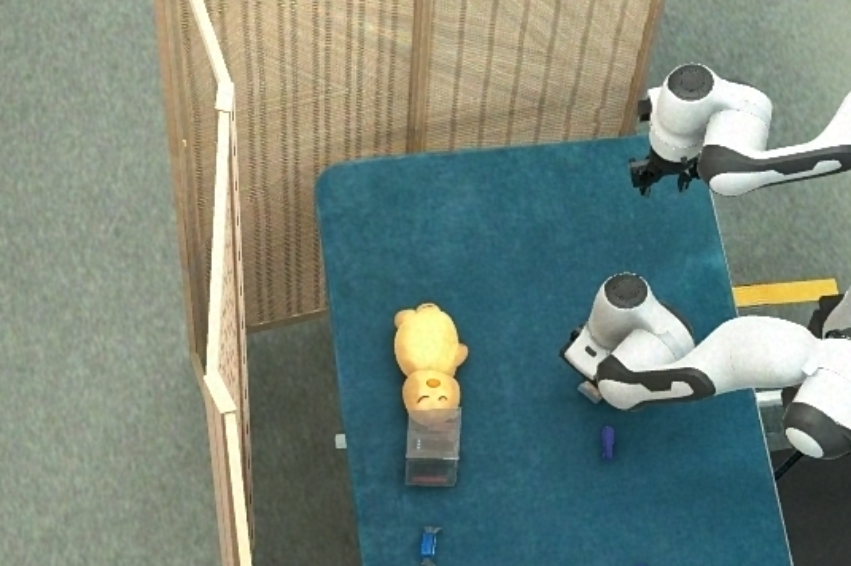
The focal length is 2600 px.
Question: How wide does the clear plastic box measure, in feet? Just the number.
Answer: 0.3

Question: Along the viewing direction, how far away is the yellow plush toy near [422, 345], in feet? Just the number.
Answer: 14.3

